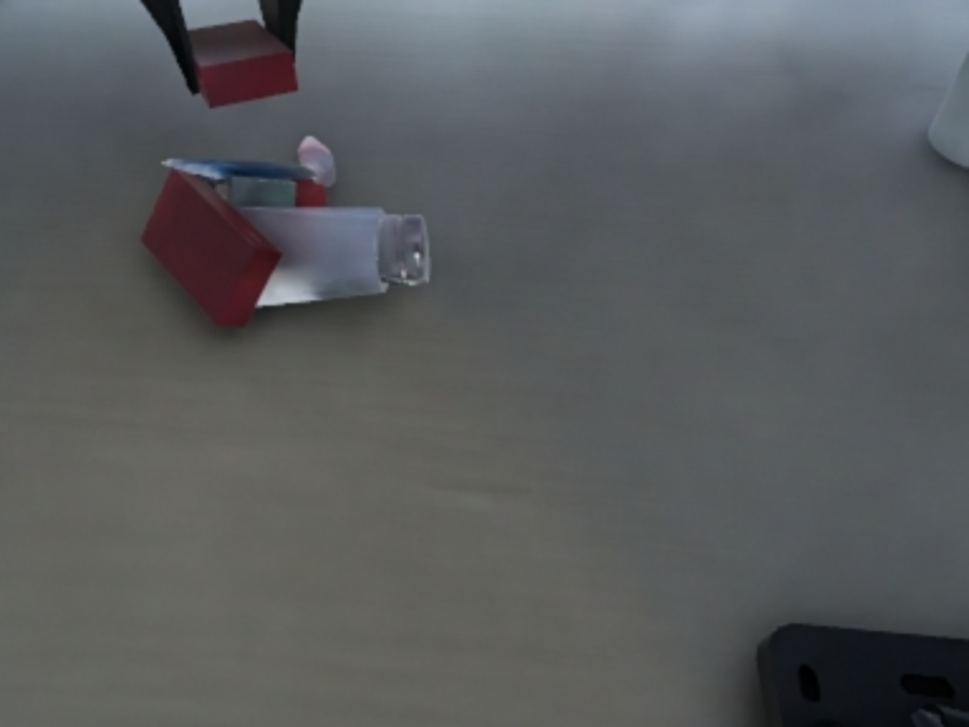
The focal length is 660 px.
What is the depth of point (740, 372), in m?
0.284
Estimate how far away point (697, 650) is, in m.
0.218
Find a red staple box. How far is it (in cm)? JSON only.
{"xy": [220, 59], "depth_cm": 28.1}
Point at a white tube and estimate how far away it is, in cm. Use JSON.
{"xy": [334, 238], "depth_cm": 28.3}
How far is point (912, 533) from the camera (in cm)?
24.2
